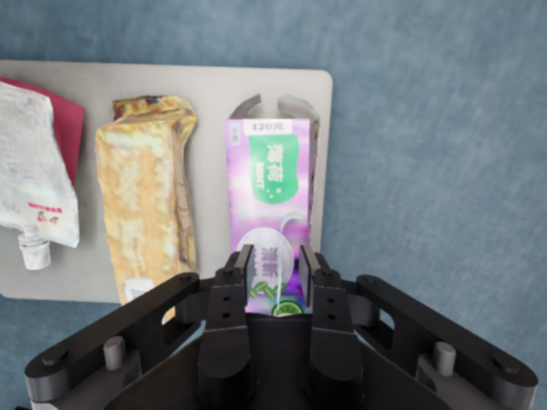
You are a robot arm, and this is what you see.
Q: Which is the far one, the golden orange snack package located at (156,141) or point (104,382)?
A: the golden orange snack package located at (156,141)
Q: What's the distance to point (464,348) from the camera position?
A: 6.8 centimetres
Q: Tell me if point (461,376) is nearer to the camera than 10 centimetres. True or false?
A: true
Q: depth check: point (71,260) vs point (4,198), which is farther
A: point (71,260)
